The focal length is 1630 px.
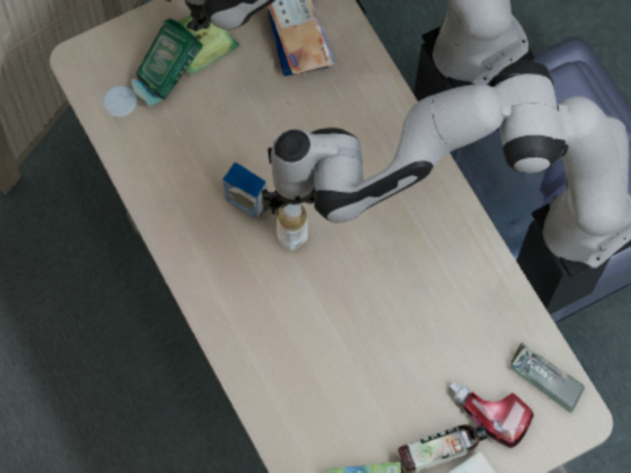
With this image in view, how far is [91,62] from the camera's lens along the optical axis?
3771mm

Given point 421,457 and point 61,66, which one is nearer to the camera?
point 421,457

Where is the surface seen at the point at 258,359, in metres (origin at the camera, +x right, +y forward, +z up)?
(-0.124, 3.527, -0.266)

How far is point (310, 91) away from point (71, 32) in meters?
0.811

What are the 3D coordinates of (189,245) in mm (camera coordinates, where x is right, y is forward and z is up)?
(-279, 3617, -19)

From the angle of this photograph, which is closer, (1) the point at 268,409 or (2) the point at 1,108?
(1) the point at 268,409

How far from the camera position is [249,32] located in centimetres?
380.2

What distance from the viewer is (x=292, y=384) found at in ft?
11.510

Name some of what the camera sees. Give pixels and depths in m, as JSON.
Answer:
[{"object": "blue box", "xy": [247, 184], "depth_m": 3.521}, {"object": "rectangular box", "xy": [555, 388], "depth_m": 3.478}, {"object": "orange biscuit package", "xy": [297, 29], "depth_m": 3.732}, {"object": "dark brown bottle", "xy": [446, 440], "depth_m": 3.409}, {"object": "dark green package", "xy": [166, 46], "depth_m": 3.723}, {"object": "red bottle", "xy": [509, 410], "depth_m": 3.451}]

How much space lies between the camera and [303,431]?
3472 mm

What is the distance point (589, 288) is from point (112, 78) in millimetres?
1229

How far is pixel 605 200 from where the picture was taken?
3227 mm

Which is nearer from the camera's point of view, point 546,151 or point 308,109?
point 546,151

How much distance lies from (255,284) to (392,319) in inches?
12.23

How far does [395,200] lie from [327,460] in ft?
2.012

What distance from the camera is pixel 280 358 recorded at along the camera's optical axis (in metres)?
3.528

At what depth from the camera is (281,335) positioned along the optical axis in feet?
11.634

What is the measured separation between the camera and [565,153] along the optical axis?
3052 mm
